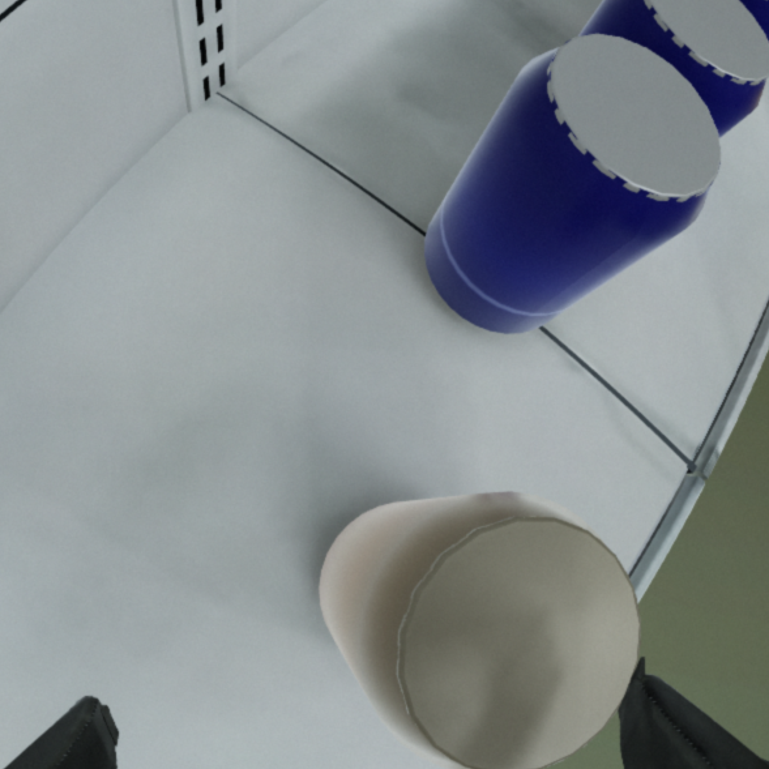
closest to end effector among point [652, 67] and the beige brown cylinder near [550, 637] = beige brown cylinder near [550, 637]
point [466, 522] left or right of hand = right
forward reach from fingertips to point [466, 522] (millimeters) = 36
point [466, 522] vertical alignment error from the gripper axis, hand camera (millimeters) = 16 up
